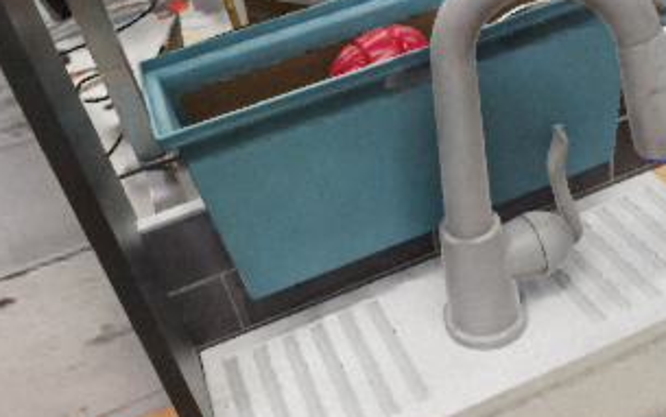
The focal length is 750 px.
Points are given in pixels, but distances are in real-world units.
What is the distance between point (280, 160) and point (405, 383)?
14.3 cm

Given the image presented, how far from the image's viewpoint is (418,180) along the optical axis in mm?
409

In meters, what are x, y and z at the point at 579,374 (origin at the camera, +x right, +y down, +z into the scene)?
(0.139, 0.093, 0.419)

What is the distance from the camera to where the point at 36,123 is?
11.57 inches

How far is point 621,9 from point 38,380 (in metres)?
0.337

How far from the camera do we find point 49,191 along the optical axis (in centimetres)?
35.5

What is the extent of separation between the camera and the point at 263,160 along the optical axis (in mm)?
370

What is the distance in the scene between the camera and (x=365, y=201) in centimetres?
40.6

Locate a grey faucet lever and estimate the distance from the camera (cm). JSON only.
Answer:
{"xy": [553, 225], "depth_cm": 40.4}

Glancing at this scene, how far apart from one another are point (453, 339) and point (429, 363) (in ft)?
0.069

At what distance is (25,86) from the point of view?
28.6 centimetres

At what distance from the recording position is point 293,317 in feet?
1.564

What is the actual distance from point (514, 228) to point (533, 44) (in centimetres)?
9.9

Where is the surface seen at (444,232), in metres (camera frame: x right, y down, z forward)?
(0.059, 0.012, 0.397)

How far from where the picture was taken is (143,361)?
0.421 meters
